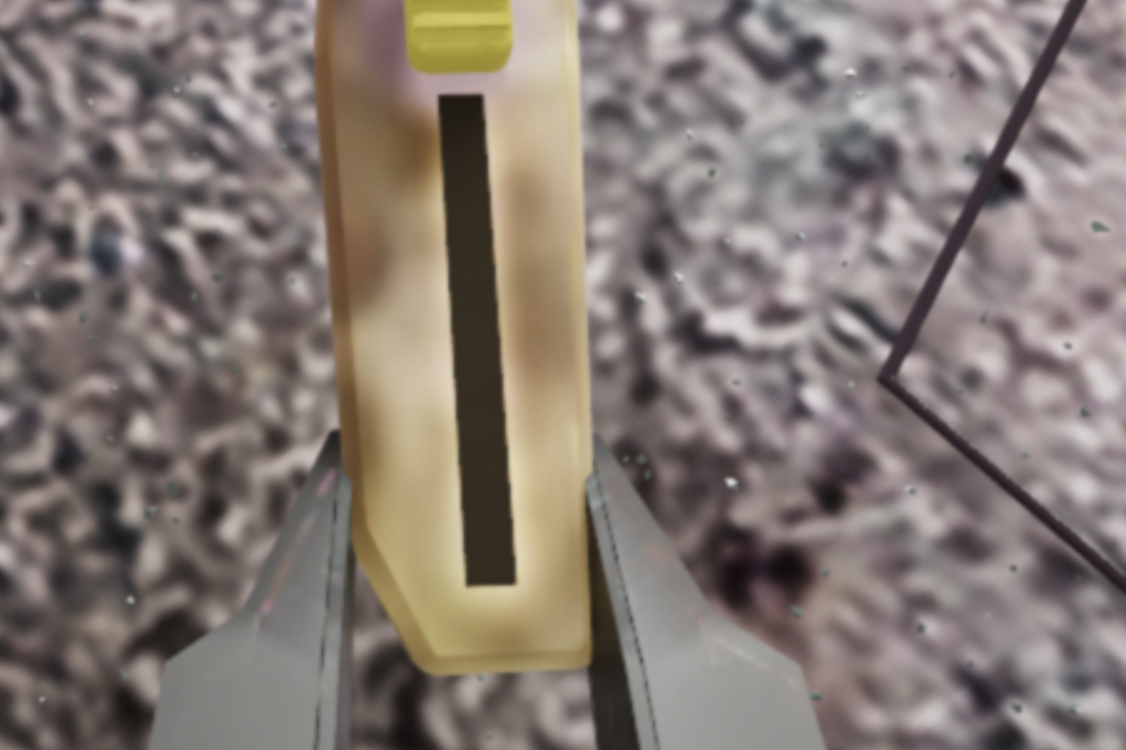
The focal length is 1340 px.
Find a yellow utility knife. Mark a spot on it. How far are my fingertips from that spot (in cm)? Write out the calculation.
Where the fingertips would meet: at (462, 442), depth ≈ 13.0 cm
Yellow utility knife: at (499, 302), depth ≈ 12.2 cm
Ahead = object depth - fingertip depth = 12.2 - 13.0 = -0.8 cm
Right of the fingertips ≈ 0.3 cm
Down from the fingertips ≈ -1.4 cm
Distance = sqrt(ahead^2 + right^2 + down^2) = sqrt((-0.8)^2 + 0.3^2 + (-1.4)^2) = 1.6 cm
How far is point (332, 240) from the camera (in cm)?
12.5
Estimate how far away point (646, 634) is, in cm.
9.9
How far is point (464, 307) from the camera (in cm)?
12.2
